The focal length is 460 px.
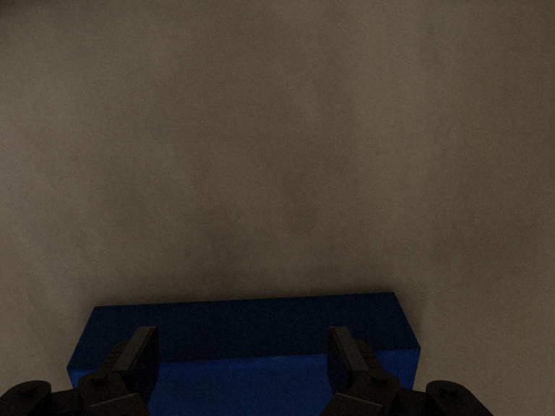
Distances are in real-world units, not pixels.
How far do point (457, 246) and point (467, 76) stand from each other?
0.085 m

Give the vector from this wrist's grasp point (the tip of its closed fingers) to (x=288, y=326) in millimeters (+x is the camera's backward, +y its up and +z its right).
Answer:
(-39, 0, 19)

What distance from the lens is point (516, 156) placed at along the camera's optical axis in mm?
211

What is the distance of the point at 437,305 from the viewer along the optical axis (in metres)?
0.251

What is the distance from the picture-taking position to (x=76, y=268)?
0.220 m

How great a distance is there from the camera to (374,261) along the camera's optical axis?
233mm

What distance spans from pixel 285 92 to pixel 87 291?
0.140 m

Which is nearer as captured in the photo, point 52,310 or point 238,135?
point 238,135

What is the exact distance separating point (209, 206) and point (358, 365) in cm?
9.9

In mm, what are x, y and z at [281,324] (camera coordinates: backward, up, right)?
(-220, -56, 2)

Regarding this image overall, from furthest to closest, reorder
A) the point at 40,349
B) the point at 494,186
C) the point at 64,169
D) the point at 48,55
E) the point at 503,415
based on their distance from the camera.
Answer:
the point at 503,415, the point at 40,349, the point at 494,186, the point at 64,169, the point at 48,55

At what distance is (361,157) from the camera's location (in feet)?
0.672

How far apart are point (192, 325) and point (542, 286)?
184mm

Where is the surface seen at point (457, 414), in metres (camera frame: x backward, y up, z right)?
(-0.121, -0.053, 0.046)

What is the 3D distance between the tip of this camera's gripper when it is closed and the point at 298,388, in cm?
4.9

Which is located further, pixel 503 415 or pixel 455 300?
pixel 503 415

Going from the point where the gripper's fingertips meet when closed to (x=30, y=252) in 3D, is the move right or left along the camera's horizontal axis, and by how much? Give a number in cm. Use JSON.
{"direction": "left", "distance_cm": 10.4}

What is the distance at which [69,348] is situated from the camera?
0.245 m

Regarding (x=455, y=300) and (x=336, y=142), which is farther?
(x=455, y=300)

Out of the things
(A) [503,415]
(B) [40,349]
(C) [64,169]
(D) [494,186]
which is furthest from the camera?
(A) [503,415]

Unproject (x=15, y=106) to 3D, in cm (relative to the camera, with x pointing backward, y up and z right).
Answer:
(-18.0, 4.1, -10.6)

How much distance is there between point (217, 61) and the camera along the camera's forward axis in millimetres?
179

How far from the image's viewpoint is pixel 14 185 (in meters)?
0.197

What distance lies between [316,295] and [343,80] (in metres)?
0.112

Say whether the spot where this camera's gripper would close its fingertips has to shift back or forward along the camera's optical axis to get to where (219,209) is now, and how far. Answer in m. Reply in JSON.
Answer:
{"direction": "forward", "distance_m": 0.031}

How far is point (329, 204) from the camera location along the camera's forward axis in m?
0.215

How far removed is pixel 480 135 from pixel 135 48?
150 millimetres
